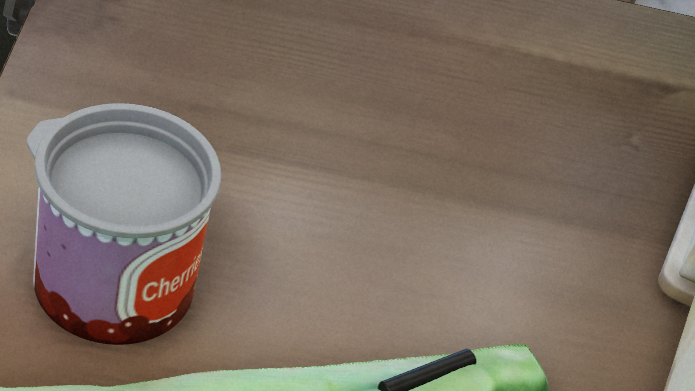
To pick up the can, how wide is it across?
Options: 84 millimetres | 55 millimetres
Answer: 55 millimetres
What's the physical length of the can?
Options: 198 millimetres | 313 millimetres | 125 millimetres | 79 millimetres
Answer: 79 millimetres
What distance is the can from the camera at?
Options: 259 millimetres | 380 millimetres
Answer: 380 millimetres
